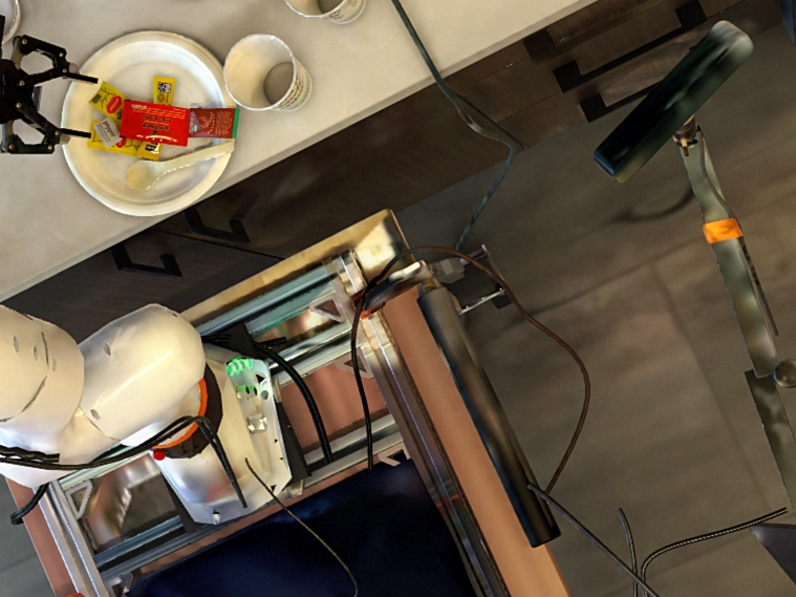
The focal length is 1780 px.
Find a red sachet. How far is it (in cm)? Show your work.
Pixel: (157, 118)
Edge pixels: (121, 118), (188, 127)
Size in the image = √((188 - 121)² + (127 - 118)²) = 68 px
Physical size ≈ 8.2 cm
Distance = focal length × physical size / size in the image = 1780 × 8.2 / 68 = 214.6 cm
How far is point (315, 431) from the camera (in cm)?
220.4
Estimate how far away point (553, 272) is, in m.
2.946
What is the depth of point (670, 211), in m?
2.907
